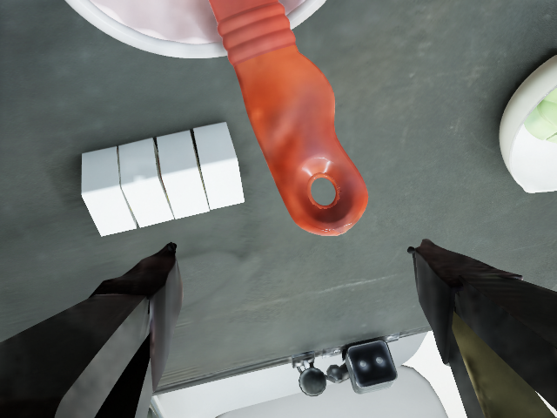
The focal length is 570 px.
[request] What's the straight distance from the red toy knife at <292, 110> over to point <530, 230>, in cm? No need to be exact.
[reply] 41 cm
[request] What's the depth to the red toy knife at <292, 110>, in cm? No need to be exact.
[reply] 18 cm
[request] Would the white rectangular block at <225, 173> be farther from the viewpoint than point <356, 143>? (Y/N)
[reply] N
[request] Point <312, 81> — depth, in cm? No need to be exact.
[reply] 18 cm
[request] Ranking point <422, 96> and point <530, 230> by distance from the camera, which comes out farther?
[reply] point <530, 230>
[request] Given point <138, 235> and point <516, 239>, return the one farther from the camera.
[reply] point <516, 239>
